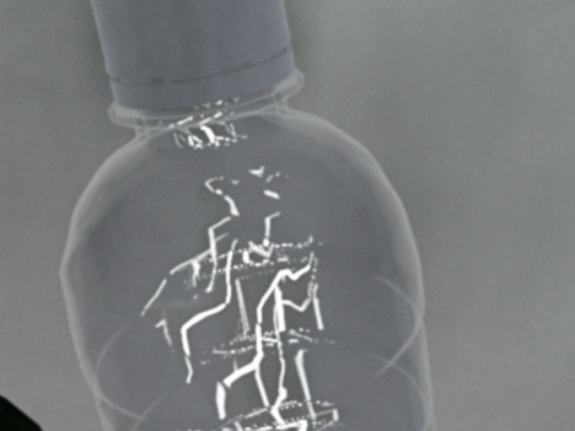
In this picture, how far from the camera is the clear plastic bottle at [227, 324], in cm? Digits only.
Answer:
12.5
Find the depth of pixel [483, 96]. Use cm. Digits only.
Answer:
17.9
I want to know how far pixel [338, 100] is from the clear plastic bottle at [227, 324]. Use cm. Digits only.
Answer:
7.0
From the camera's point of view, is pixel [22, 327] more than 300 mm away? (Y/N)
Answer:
N
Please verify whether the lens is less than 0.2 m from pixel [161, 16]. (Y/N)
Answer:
Y
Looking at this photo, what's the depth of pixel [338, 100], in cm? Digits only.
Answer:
17.9
